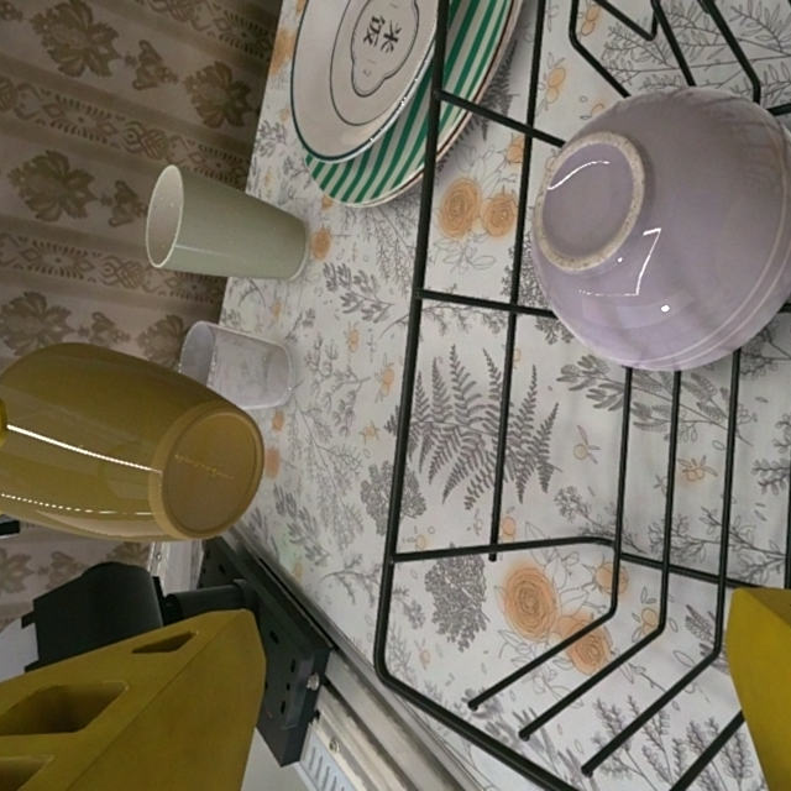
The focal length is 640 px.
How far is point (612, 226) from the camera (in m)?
0.232
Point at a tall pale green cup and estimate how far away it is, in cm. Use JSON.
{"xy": [179, 225], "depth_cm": 48.5}
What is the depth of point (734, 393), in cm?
25.7
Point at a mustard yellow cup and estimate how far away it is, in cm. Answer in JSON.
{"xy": [87, 459], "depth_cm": 21.1}
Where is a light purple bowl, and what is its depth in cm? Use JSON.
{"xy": [666, 195], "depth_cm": 22.0}
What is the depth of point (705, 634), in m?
0.286
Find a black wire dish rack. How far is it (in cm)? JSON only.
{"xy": [394, 684], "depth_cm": 25.2}
